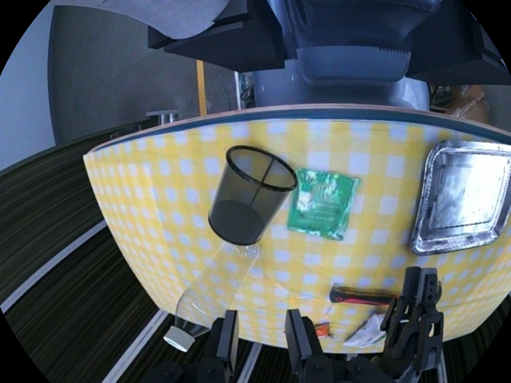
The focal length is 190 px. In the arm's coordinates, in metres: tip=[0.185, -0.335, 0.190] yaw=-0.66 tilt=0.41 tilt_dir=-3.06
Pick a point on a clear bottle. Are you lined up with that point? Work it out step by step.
Clear bottle: at (209, 299)
Spot straight below the gripper: (301, 194)
Offset right in the picture ≈ -0.076 m
Offset up in the picture ≈ -0.079 m
Picture right, in the arm's axes = (cos(yaw), sin(yaw)) = (cos(-0.66), sin(-0.66)) = (0.790, -0.613)
Picture up, in the arm's axes = (-sin(yaw), cos(yaw)) = (0.613, 0.790)
Move = offset right × picture right + offset up × picture up = -0.076 × (0.790, -0.613) + (-0.079) × (0.613, 0.790) = (-0.108, -0.016) m
Goal = tip + move = (0.185, -0.335) + (-0.108, -0.016) = (0.077, -0.351) m
Length of the move = √((-0.108)² + (-0.016)²) = 0.109 m
Lined up (within 0.02 m)? 0.109 ≥ 0.02, so no
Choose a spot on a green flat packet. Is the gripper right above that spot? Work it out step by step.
Green flat packet: at (328, 212)
Spot straight below the gripper: (301, 194)
Offset right in the picture ≈ 0.041 m
Offset up in the picture ≈ -0.022 m
Picture right, in the arm's axes = (cos(yaw), sin(yaw)) = (cos(-0.66), sin(-0.66)) = (0.790, -0.613)
Picture up, in the arm's axes = (-sin(yaw), cos(yaw)) = (0.613, 0.790)
Move = offset right × picture right + offset up × picture up = 0.041 × (0.790, -0.613) + (-0.022) × (0.613, 0.790) = (0.019, -0.043) m
Goal = tip + move = (0.185, -0.335) + (0.019, -0.043) = (0.204, -0.378) m
Length of the move = √(0.019² + (-0.043)²) = 0.047 m
Lined up (within 0.02 m)? 0.047 ≥ 0.02, so no
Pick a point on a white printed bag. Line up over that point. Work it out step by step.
White printed bag: at (374, 323)
Spot straight below the gripper: (301, 194)
Offset right in the picture ≈ 0.218 m
Offset up in the picture ≈ -0.280 m
Picture right, in the arm's axes = (cos(yaw), sin(yaw)) = (cos(-0.66), sin(-0.66)) = (0.790, -0.613)
Picture up, in the arm's axes = (-sin(yaw), cos(yaw)) = (0.613, 0.790)
Move = offset right × picture right + offset up × picture up = 0.218 × (0.790, -0.613) + (-0.280) × (0.613, 0.790) = (0.001, -0.355) m
Goal = tip + move = (0.185, -0.335) + (0.001, -0.355) = (0.186, -0.690) m
Length of the move = √(0.001² + (-0.355)²) = 0.355 m
Lined up before the move (within 0.02 m)? 0.355 ≥ 0.02, so no
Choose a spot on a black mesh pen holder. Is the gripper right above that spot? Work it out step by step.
Black mesh pen holder: at (237, 200)
Spot straight below the gripper: (301, 194)
Offset right in the picture ≈ -0.060 m
Offset up in the picture ≈ 0.022 m, ignoring height (the point only appears below the landing spot because of the viewpoint)
Picture right, in the arm's axes = (cos(yaw), sin(yaw)) = (cos(-0.66), sin(-0.66)) = (0.790, -0.613)
Picture up, in the arm's axes = (-sin(yaw), cos(yaw)) = (0.613, 0.790)
Move = offset right × picture right + offset up × picture up = -0.060 × (0.790, -0.613) + 0.022 × (0.613, 0.790) = (-0.034, 0.054) m
Goal = tip + move = (0.185, -0.335) + (-0.034, 0.054) = (0.151, -0.281) m
Length of the move = √((-0.034)² + 0.054²) = 0.064 m
Lined up (within 0.02 m)? 0.064 ≥ 0.02, so no
